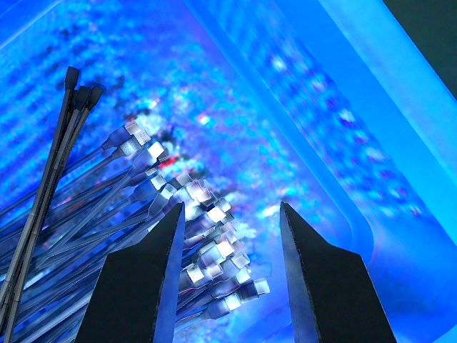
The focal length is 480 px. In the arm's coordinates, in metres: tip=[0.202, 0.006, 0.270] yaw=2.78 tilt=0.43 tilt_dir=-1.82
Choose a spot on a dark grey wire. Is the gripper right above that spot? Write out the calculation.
Dark grey wire: pixel (26, 231)
Going straight down, the gripper lands at: (243, 178)
Error right in the picture ≈ -0.133 m
Error up in the picture ≈ -0.031 m
Picture right, in the arm's axes = (cos(yaw), sin(yaw)) = (cos(2.78), sin(2.78)) = (-0.935, 0.354)
Picture up, in the arm's axes = (-sin(yaw), cos(yaw)) = (-0.354, -0.935)
Move = error right × picture right + error up × picture up = -0.133 × (-0.935, 0.354) + (-0.031) × (-0.354, -0.935) = (0.135, -0.018) m
New position = tip + move = (0.202, 0.006) + (0.135, -0.018) = (0.337, -0.012) m
Distance to move = √(0.135² + (-0.018)²) = 0.136 m
Lined up (within 0.02 m)? 0.136 ≥ 0.02, so no
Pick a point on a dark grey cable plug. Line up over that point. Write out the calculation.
Dark grey cable plug: pixel (72, 75)
Going straight down, the gripper lands at: (243, 178)
Error right in the picture ≈ -0.112 m
Error up in the picture ≈ 0.067 m
Picture right, in the arm's axes = (cos(yaw), sin(yaw)) = (cos(2.78), sin(2.78)) = (-0.935, 0.354)
Picture up, in the arm's axes = (-sin(yaw), cos(yaw)) = (-0.354, -0.935)
Move = error right × picture right + error up × picture up = -0.112 × (-0.935, 0.354) + 0.067 × (-0.354, -0.935) = (0.081, -0.102) m
New position = tip + move = (0.202, 0.006) + (0.081, -0.102) = (0.283, -0.096) m
Distance to move = √(0.081² + (-0.102)²) = 0.130 m
Lined up before moving (within 0.02 m)? 0.130 ≥ 0.02, so no
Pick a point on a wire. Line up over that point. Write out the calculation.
Wire: pixel (45, 329)
Going straight down, the gripper lands at: (243, 178)
Error right in the picture ≈ -0.119 m
Error up in the picture ≈ -0.090 m
Picture right, in the arm's axes = (cos(yaw), sin(yaw)) = (cos(2.78), sin(2.78)) = (-0.935, 0.354)
Picture up, in the arm's axes = (-sin(yaw), cos(yaw)) = (-0.354, -0.935)
Move = error right × picture right + error up × picture up = -0.119 × (-0.935, 0.354) + (-0.090) × (-0.354, -0.935) = (0.143, 0.042) m
New position = tip + move = (0.202, 0.006) + (0.143, 0.042) = (0.345, 0.048) m
Distance to move = √(0.143² + 0.042²) = 0.149 m
Lined up before moving (within 0.02 m)? 0.149 ≥ 0.02, so no
